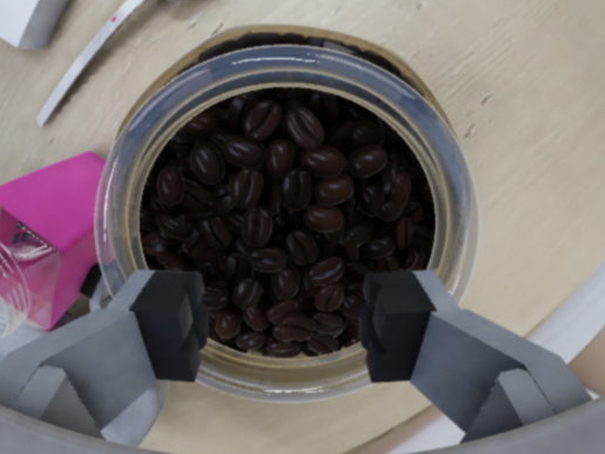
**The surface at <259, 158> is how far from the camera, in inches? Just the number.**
3.0

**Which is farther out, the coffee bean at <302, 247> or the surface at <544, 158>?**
surface at <544, 158>

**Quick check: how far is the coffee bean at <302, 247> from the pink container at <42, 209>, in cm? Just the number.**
12.5

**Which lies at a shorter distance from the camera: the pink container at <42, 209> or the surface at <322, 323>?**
surface at <322, 323>

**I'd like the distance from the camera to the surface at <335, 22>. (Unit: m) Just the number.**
0.172

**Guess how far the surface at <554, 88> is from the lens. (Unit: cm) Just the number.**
18.5

